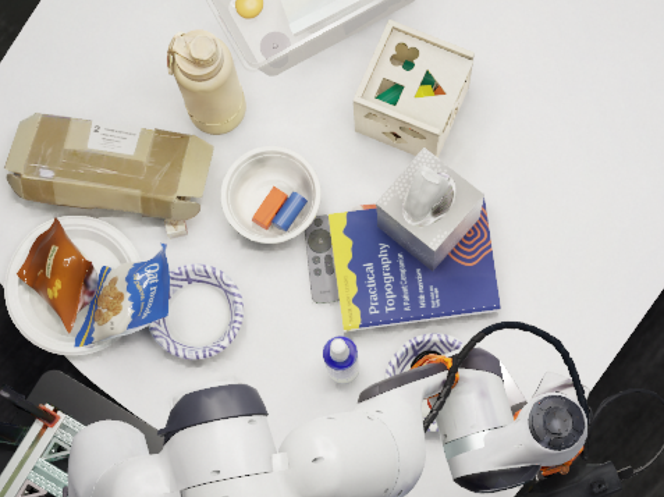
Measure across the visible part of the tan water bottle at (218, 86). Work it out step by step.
Real size ≈ 8.9 cm
Opposite edges: (183, 99), (239, 79)
Size in the image = √((239 − 183)² + (99 − 79)²) = 59 px
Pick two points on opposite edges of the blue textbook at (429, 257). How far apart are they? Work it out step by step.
Real size ≈ 24.3 cm
Opposite edges: (335, 270), (492, 249)
Size in the image = √((492 − 335)² + (270 − 249)²) = 158 px
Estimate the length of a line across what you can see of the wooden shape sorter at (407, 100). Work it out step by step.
Real size ≈ 19.1 cm
Opposite edges: (390, 145), (433, 36)
Size in the image = √((433 − 390)² + (145 − 36)²) = 117 px
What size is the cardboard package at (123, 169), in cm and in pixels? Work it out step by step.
Real size ≈ 31.6 cm
Opposite edges: (9, 153), (205, 181)
Size in the image = √((205 − 9)² + (181 − 153)²) = 198 px
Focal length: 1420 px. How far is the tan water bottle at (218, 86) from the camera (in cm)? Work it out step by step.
Distance = focal length × real size / size in the image = 1420 × 8.9 / 59 = 214.2 cm
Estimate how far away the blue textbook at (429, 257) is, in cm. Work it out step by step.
Distance = focal length × real size / size in the image = 1420 × 24.3 / 158 = 218.4 cm
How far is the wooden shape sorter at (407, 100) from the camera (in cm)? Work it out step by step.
Distance = focal length × real size / size in the image = 1420 × 19.1 / 117 = 231.8 cm
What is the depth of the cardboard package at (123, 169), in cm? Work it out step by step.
Distance = focal length × real size / size in the image = 1420 × 31.6 / 198 = 226.6 cm
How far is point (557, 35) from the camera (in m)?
2.27
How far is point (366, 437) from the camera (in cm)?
153.0
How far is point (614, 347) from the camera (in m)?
2.19
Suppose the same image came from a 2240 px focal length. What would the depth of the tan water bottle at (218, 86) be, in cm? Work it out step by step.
Distance = focal length × real size / size in the image = 2240 × 8.9 / 59 = 337.9 cm
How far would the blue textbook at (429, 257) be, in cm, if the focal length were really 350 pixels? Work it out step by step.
Distance = focal length × real size / size in the image = 350 × 24.3 / 158 = 53.8 cm
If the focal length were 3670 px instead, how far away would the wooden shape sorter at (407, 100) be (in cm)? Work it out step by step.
Distance = focal length × real size / size in the image = 3670 × 19.1 / 117 = 599.1 cm
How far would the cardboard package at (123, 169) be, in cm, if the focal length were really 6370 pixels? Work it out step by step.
Distance = focal length × real size / size in the image = 6370 × 31.6 / 198 = 1016.6 cm
